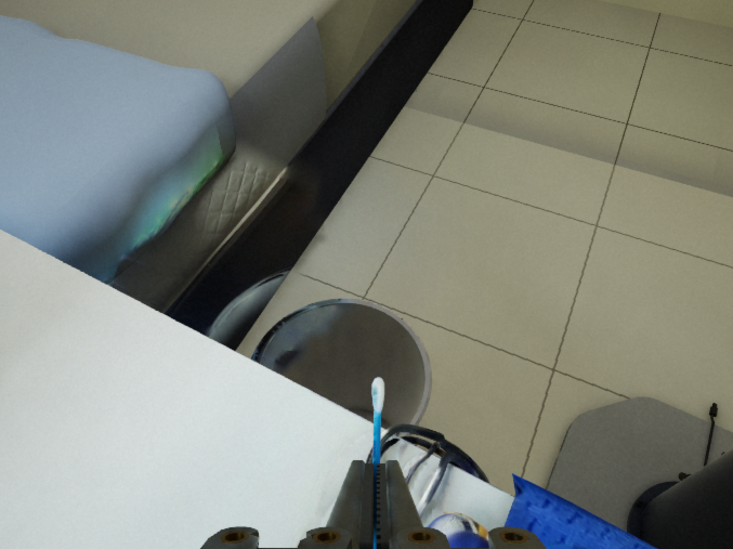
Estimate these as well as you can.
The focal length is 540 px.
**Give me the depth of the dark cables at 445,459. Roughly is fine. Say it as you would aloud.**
Twenty-six centimetres.

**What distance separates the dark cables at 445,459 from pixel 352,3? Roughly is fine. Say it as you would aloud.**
One hundred seven centimetres.

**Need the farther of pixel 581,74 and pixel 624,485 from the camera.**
Pixel 581,74.

